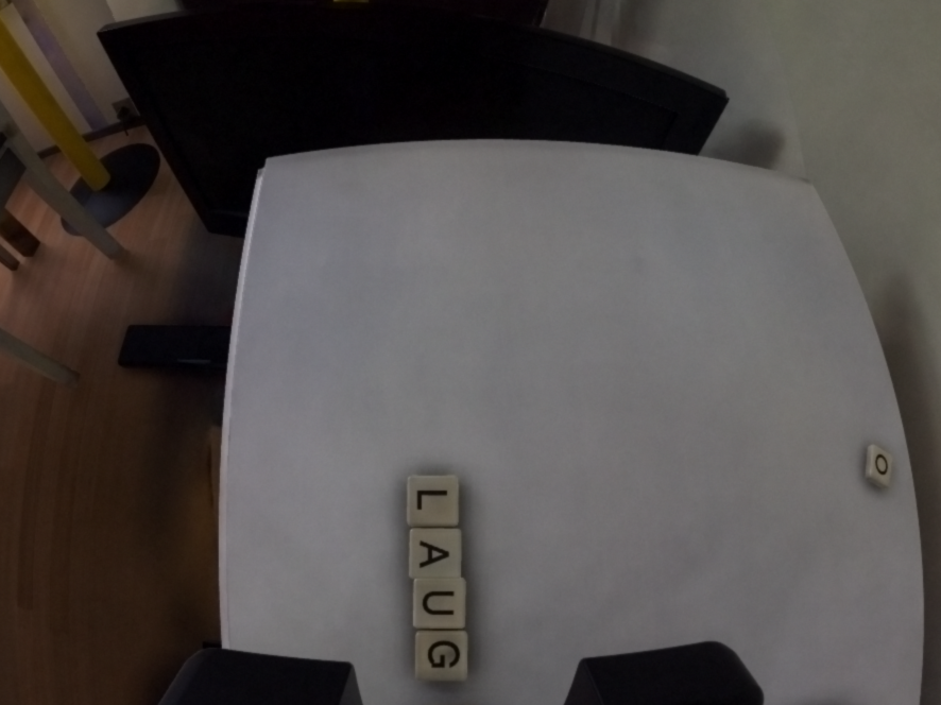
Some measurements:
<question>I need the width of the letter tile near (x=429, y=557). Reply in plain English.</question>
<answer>The real width of the letter tile near (x=429, y=557) is roughly 1.9 cm.</answer>
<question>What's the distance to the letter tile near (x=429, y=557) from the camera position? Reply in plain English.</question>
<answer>The distance from the camera to the letter tile near (x=429, y=557) is 17.1 cm.</answer>
